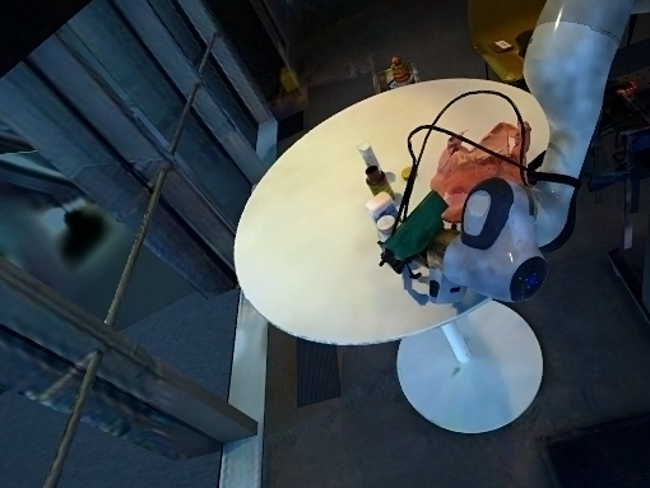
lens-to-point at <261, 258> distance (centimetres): 113.4
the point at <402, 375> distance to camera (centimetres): 187.7
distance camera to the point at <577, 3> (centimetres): 52.2
